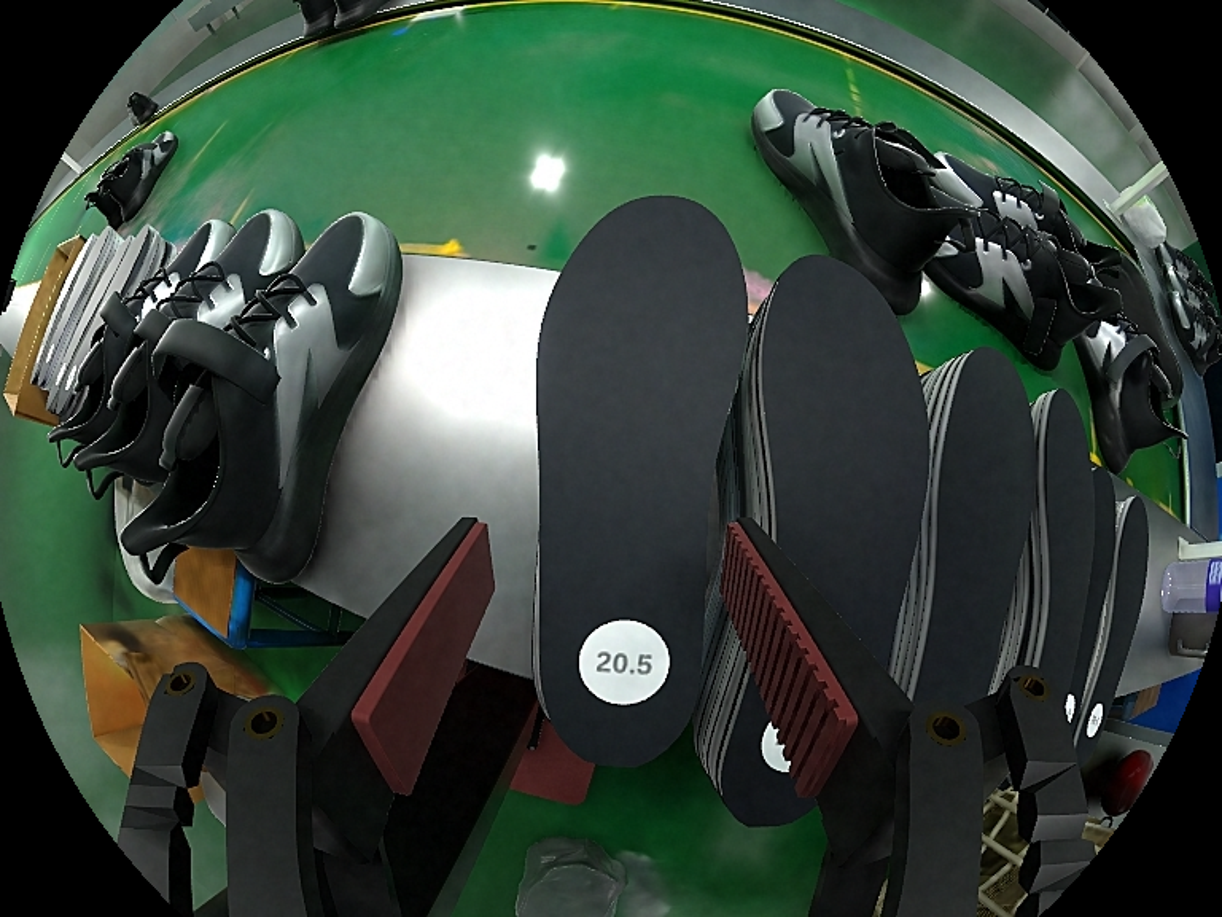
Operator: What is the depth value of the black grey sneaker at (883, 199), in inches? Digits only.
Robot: 8
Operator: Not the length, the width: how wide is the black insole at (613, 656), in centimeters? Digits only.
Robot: 6
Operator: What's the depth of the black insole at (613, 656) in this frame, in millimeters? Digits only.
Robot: 129
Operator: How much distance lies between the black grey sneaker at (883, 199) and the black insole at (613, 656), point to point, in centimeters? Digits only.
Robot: 31
